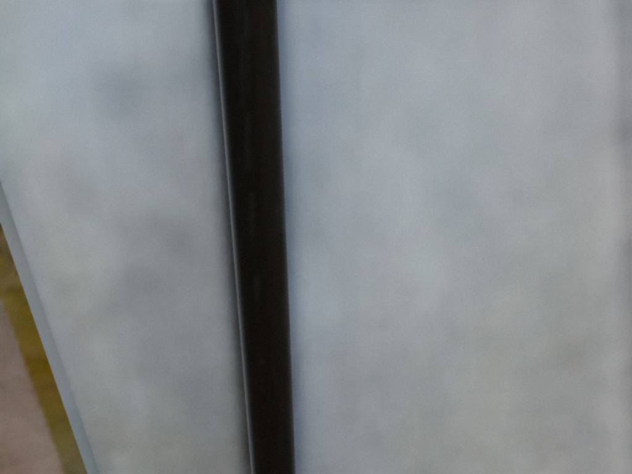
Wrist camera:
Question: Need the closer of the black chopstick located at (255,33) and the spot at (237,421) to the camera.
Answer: The black chopstick located at (255,33).

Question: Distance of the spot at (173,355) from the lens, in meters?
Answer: 0.102 meters.

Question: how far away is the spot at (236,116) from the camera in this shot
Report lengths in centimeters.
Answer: 8.4 centimeters.

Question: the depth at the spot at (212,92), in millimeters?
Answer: 90 millimeters.

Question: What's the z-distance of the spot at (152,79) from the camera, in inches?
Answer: 3.5 inches.

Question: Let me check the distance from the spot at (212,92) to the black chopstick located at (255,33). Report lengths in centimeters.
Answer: 1.2 centimeters.

